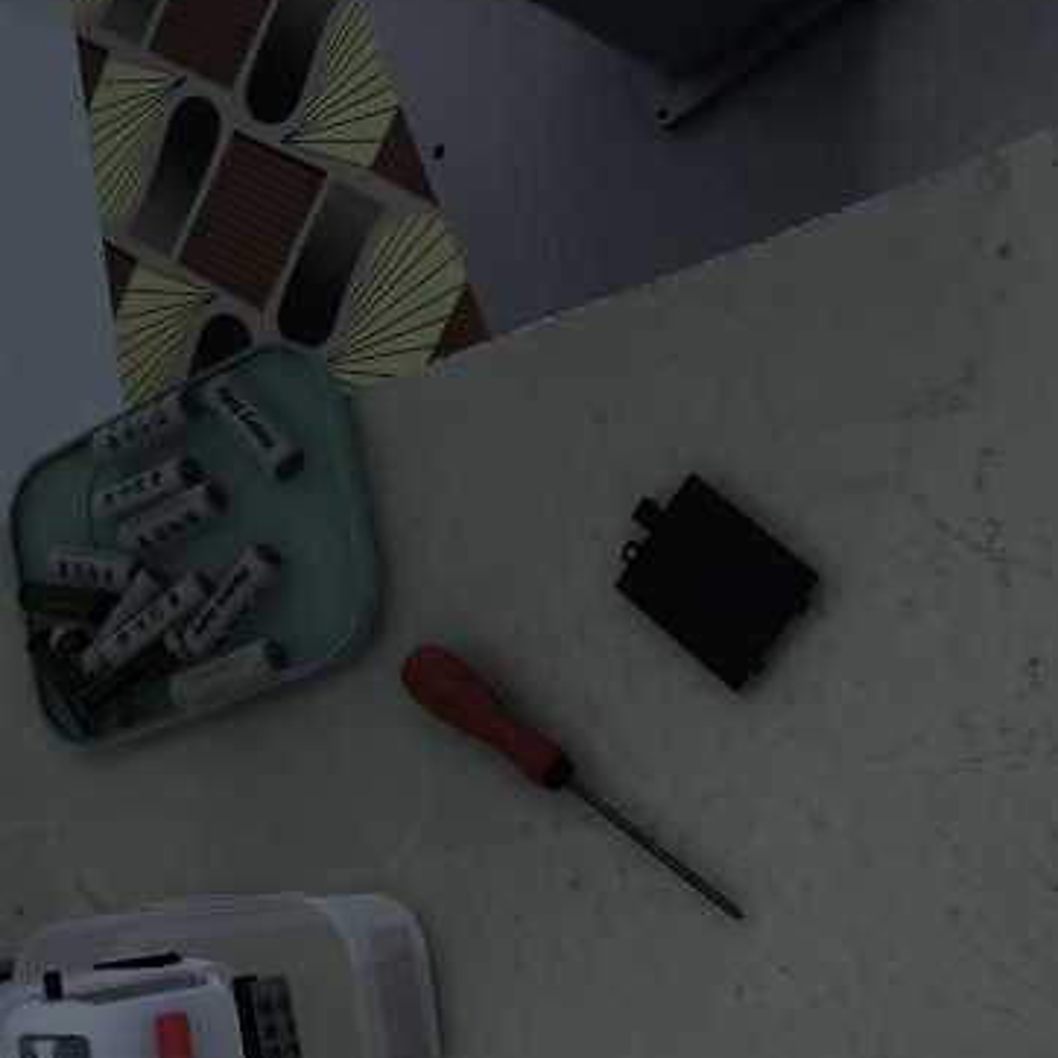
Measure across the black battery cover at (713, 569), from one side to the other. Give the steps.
Physical size ≈ 4.4 cm
Opposite edges: (664, 631), (753, 521)
Size in the image = √((753 − 664)² + (631 − 521)²) = 141 px
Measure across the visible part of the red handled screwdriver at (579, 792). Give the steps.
Physical size ≈ 13.9 cm
Opposite edges: (409, 656), (735, 917)
Size in the image = √((735 − 409)² + (917 − 656)²) = 418 px
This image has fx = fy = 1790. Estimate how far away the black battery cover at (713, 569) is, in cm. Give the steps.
Depth = focal length × physical size / size in the image = 1790 × 4.4 / 141 = 55.9 cm
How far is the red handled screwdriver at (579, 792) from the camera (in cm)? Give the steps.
Depth = focal length × physical size / size in the image = 1790 × 13.9 / 418 = 59.5 cm
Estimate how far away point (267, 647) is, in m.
0.65
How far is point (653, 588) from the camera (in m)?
0.56
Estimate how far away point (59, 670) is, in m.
0.71
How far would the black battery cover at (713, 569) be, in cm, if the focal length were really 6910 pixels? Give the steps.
Depth = focal length × physical size / size in the image = 6910 × 4.4 / 141 = 215.6 cm
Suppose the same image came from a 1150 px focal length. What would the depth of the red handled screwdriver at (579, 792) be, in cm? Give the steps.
Depth = focal length × physical size / size in the image = 1150 × 13.9 / 418 = 38.2 cm
